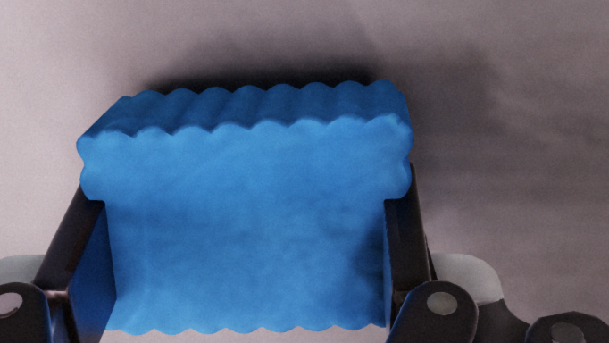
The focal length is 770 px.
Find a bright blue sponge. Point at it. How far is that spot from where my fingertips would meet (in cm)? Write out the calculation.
Where the fingertips would meet: at (258, 179), depth ≈ 16.9 cm
Bright blue sponge: at (238, 218), depth ≈ 14.8 cm
Forward = object depth - fingertip depth = 14.8 - 16.9 = -2.1 cm
Right of the fingertips ≈ -0.1 cm
Down from the fingertips ≈ 0.5 cm
Distance = sqrt(forward^2 + right^2 + down^2) = sqrt((-2.1)^2 + (-0.1)^2 + 0.5^2) = 2.2 cm
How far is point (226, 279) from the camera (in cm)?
15.2
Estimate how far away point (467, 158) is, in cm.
18.4
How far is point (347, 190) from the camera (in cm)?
14.7
